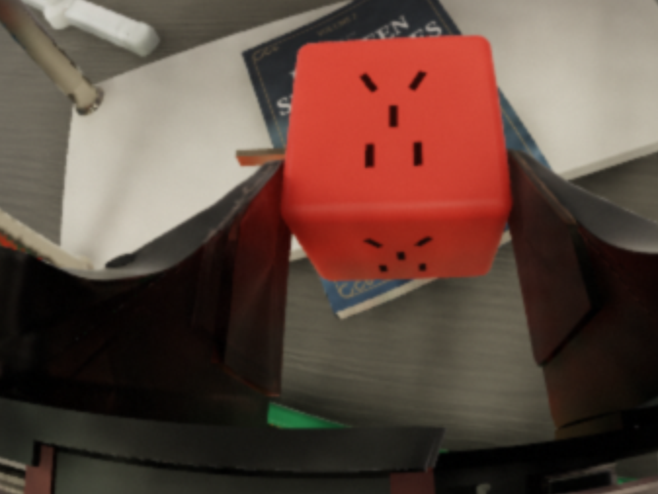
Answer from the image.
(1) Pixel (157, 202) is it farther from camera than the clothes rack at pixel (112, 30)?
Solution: No.
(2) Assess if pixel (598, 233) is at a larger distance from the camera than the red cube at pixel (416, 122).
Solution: No.
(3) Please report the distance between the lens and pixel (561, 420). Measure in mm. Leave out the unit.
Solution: 107
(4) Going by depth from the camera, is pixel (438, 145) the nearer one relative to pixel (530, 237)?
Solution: No.
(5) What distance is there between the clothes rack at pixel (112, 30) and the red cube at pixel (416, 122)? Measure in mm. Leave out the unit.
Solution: 506
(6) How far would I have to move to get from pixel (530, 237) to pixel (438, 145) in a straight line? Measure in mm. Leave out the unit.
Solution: 36
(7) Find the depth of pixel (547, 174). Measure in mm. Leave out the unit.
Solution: 111
